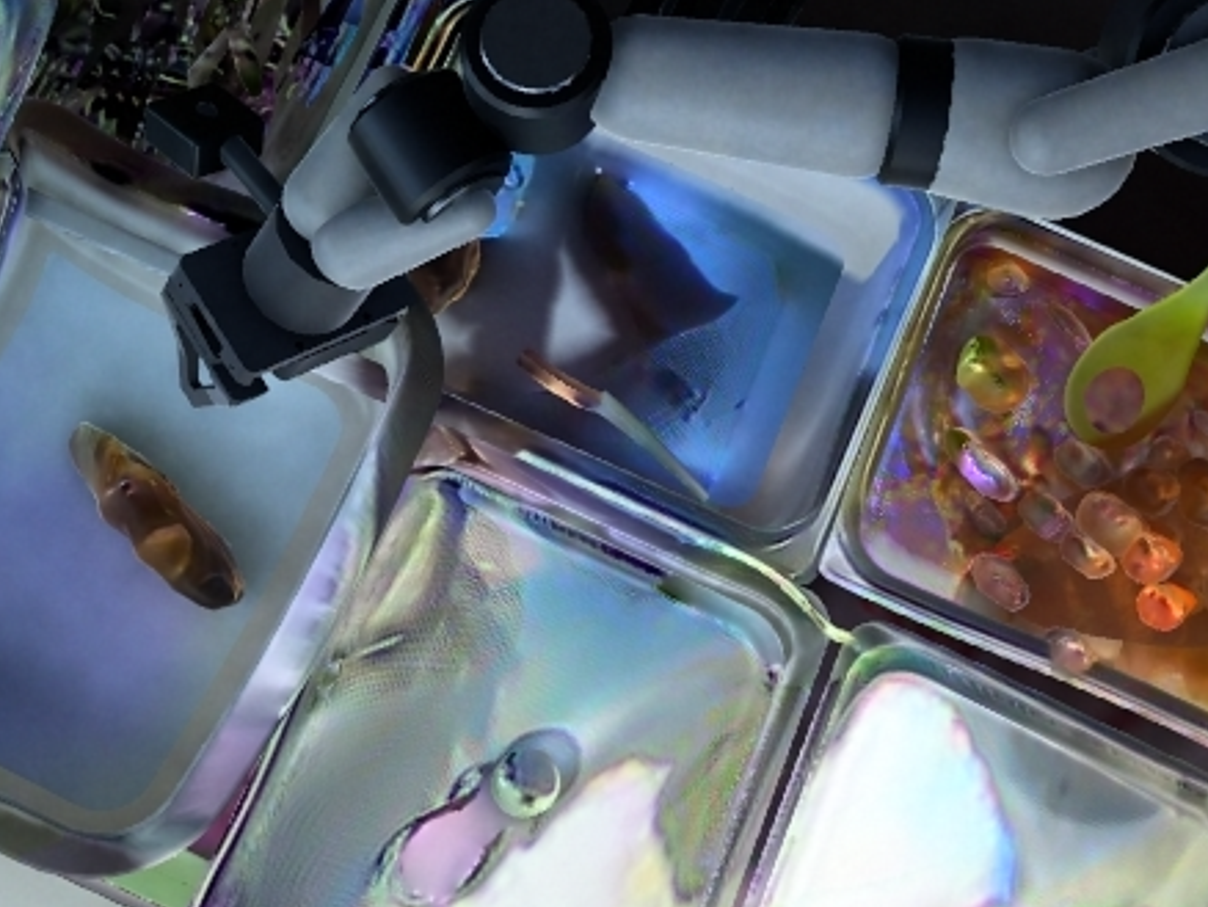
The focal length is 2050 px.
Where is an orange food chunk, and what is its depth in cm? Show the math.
Position in the image: (983, 357)
Edges: (965, 347), (1019, 402)
Span in the image = √((1019 - 965)² + (402 - 347)²) = 77 px
Real span ≈ 4.6 cm
Depth = focal length × real span / span in the image = 2050 × 4.6 / 77 = 122.5 cm
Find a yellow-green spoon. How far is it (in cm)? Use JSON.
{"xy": [1134, 345], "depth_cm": 123.3}
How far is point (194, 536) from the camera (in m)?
1.10
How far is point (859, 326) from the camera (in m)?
1.22
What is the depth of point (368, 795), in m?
1.05
